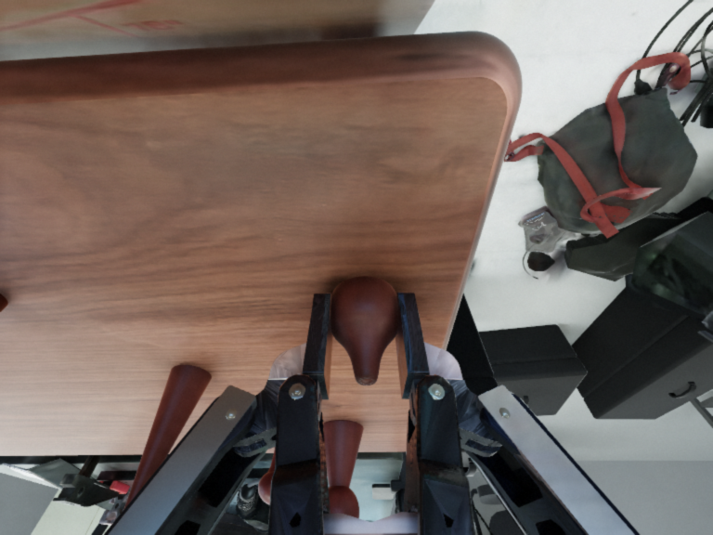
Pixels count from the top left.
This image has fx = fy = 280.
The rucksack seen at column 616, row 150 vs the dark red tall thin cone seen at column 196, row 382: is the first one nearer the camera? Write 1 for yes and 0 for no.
0
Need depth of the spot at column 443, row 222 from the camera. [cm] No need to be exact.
10 cm
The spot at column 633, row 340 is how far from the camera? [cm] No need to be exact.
115 cm
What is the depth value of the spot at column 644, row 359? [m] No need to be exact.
1.11 m
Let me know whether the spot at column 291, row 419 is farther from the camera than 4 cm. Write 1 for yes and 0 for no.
1
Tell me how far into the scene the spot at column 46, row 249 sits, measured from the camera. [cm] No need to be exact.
11 cm
